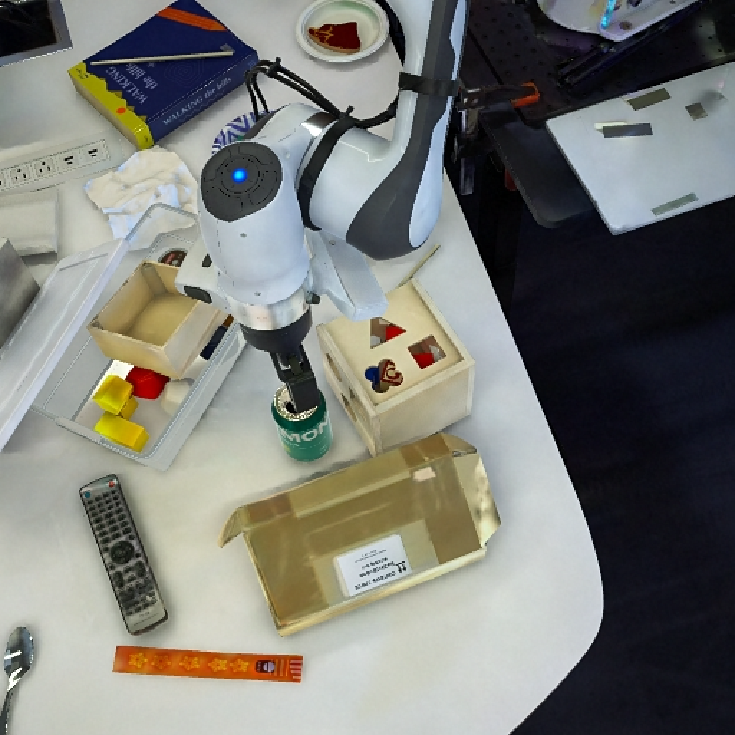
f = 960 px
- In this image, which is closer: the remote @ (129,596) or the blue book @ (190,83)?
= remote
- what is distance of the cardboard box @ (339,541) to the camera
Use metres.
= 1.08
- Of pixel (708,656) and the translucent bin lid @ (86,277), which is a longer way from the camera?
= pixel (708,656)
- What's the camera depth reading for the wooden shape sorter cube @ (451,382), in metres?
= 1.13
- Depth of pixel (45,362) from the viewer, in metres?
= 1.15
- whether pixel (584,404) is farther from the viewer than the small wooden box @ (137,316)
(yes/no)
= Yes.
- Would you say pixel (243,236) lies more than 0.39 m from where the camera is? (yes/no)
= Yes.
